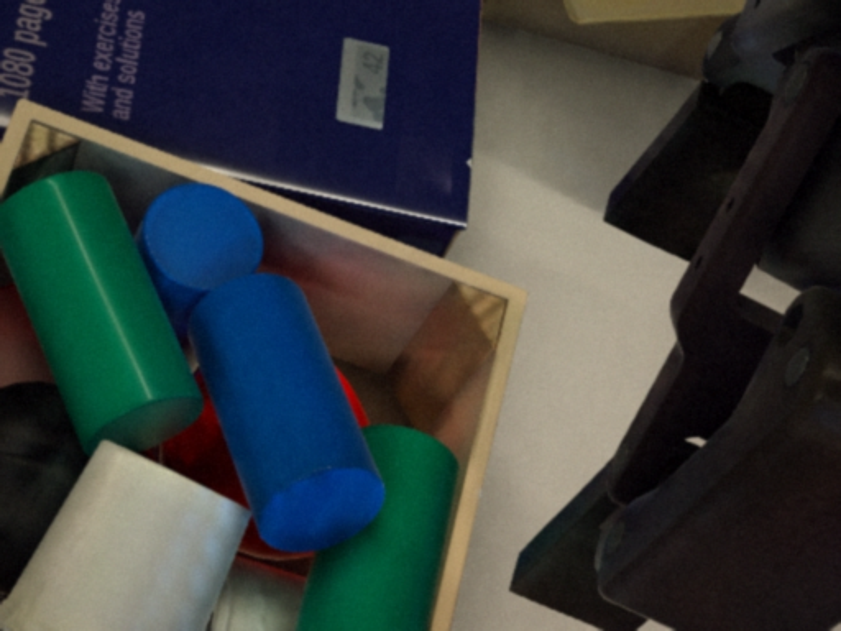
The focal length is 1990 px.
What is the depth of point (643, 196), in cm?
35.9
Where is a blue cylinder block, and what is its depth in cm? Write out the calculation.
Pixel: (311, 431)
Endpoints: (234, 277), (334, 544)
Size in pixels = √((334 - 234)² + (544 - 277)²) = 285 px
Real size ≈ 6.6 cm
Distance from the camera = focal length × real size / size in pixels = 1990 × 6.6 / 285 = 46.1 cm
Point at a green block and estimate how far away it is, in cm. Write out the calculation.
Pixel: (68, 229)
Endpoints: (41, 179), (152, 446)
Size in pixels = √((152 - 41)² + (446 - 179)²) = 289 px
Real size ≈ 6.6 cm
Distance from the camera = focal length × real size / size in pixels = 1990 × 6.6 / 289 = 45.4 cm
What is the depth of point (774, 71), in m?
0.316
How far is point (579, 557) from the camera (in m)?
0.305
